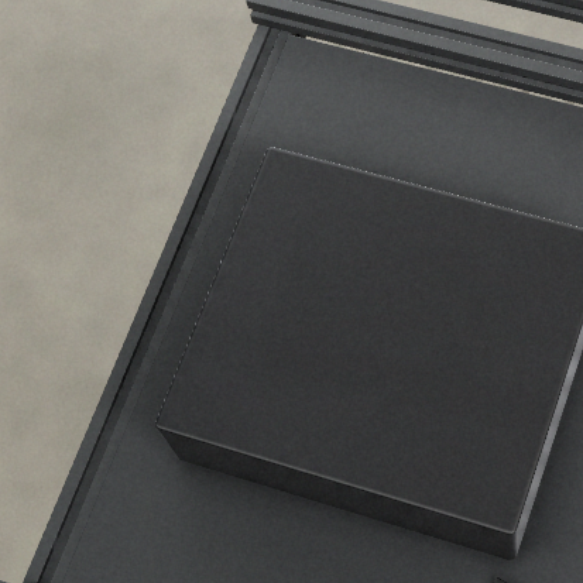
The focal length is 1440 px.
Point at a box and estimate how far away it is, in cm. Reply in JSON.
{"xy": [338, 275], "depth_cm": 101.9}
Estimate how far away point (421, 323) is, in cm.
100.2
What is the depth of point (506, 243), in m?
1.017
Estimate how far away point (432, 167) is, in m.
1.120
